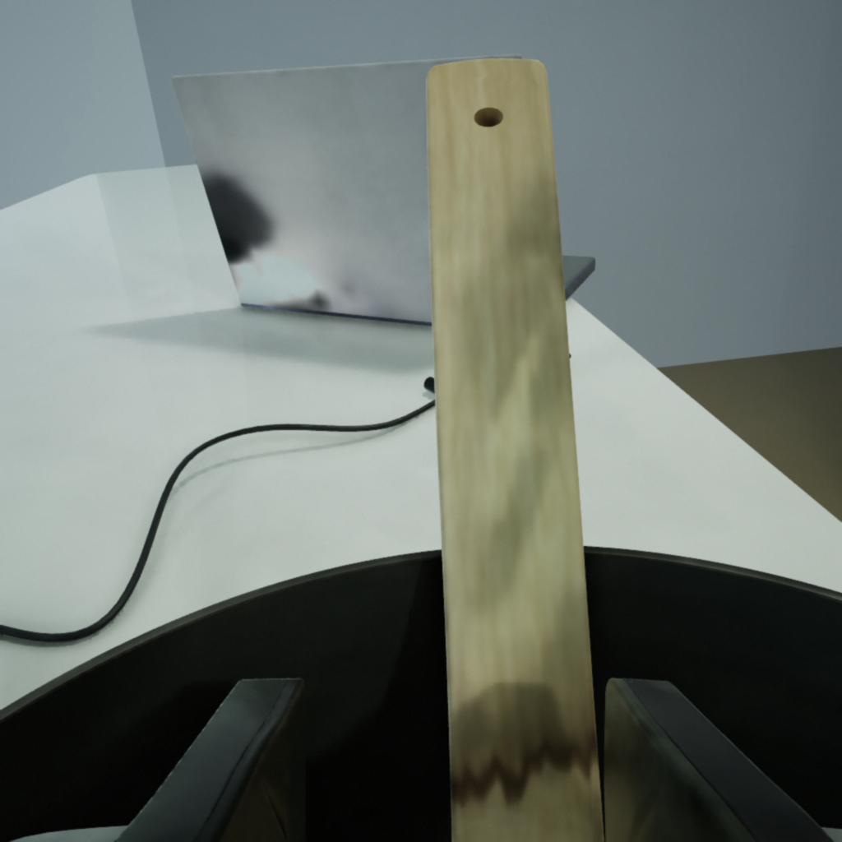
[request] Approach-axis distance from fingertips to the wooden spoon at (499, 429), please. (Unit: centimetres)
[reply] 3.3
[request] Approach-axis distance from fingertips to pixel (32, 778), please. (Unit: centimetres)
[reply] 1.3
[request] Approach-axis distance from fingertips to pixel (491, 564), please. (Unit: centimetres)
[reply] 2.5
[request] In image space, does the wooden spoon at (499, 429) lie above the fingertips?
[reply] yes
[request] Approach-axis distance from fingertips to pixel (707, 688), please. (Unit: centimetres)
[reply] 3.1
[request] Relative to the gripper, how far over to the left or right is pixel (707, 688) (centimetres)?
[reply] right 4.1
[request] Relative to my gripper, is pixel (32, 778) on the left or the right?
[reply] left
